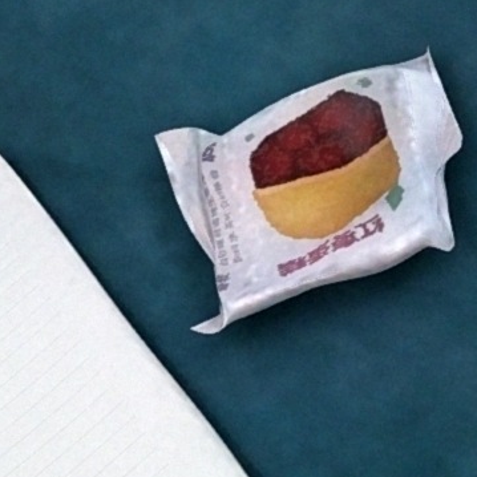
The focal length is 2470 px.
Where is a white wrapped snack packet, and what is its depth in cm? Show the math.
Position in the image: (362, 203)
Opposite edges: (192, 231), (460, 144)
Span in pixels = √((460 - 192)² + (231 - 144)²) = 282 px
Actual span ≈ 10.3 cm
Depth = focal length · actual span / span in pixels = 2470 · 10.3 / 282 = 90.2 cm
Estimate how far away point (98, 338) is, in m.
0.898
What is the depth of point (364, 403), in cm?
85.4
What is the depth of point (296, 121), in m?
0.892
